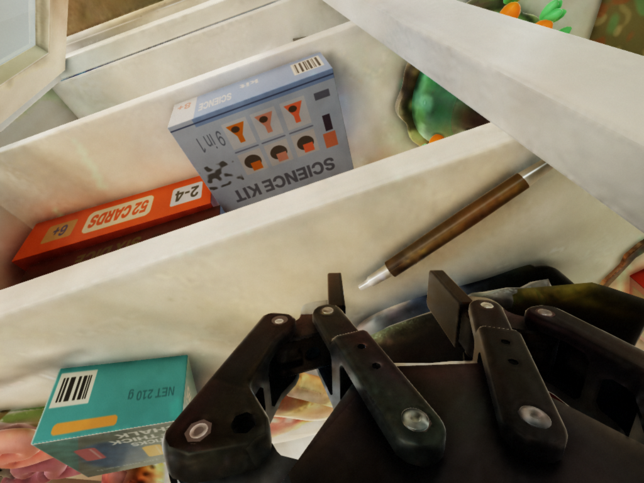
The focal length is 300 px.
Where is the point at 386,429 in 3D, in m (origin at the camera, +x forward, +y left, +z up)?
(0.066, -0.014, -0.041)

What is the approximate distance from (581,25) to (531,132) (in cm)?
44.1

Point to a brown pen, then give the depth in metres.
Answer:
(497, 199), 0.169 metres

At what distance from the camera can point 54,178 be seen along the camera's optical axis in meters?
0.41

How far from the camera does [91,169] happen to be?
1.334 ft

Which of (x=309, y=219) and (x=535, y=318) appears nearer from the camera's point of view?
(x=535, y=318)

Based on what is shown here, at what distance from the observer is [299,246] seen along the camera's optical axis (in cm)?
17.7

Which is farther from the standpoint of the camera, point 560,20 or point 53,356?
point 560,20

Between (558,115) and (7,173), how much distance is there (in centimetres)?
56.4

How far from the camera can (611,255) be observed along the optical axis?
269mm

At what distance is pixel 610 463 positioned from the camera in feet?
0.20

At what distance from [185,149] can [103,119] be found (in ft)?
0.38

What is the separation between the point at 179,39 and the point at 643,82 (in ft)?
2.21

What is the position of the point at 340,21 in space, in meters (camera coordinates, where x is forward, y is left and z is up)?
(0.601, -0.037, 0.435)

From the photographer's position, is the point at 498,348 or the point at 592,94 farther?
the point at 592,94

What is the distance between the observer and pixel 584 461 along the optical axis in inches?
2.44

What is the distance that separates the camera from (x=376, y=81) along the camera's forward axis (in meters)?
0.40

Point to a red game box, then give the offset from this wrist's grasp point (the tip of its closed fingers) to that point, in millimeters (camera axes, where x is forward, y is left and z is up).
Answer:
(102, 213), offset (259, 340, 64)

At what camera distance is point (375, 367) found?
0.271 feet

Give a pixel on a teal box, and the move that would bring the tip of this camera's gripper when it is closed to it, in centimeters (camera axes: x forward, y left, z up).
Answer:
[105, 422], offset (2.7, 17.1, -9.1)
